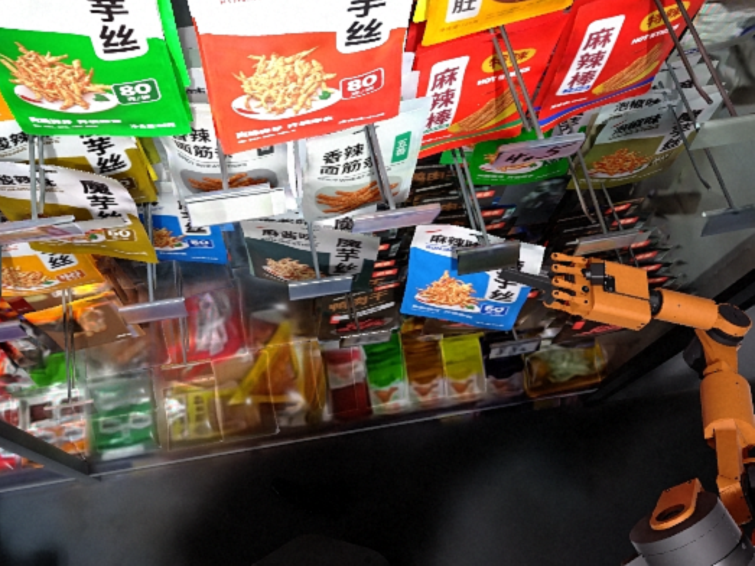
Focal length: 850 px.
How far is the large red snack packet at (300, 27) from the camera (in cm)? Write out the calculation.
Actual span ~ 16.9 cm
Edges: (203, 49), (411, 4)
Span in pixels = sqrt((411 - 203)**2 + (49 - 4)**2) = 213 px
Depth = focal length * actual span / span in pixels = 850 * 16.9 / 213 = 67.4 cm
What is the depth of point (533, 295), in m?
1.489
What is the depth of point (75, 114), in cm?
79.5
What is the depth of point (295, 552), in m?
1.566
